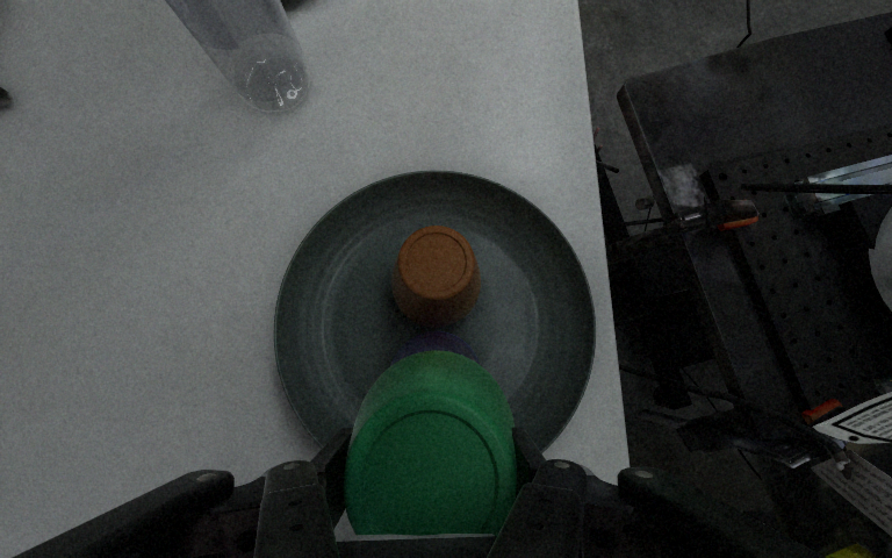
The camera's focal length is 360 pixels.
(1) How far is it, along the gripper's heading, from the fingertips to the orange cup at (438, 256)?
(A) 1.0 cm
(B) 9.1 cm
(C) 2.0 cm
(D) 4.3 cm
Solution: (B)
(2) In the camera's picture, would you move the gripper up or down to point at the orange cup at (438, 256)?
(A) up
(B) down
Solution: (A)
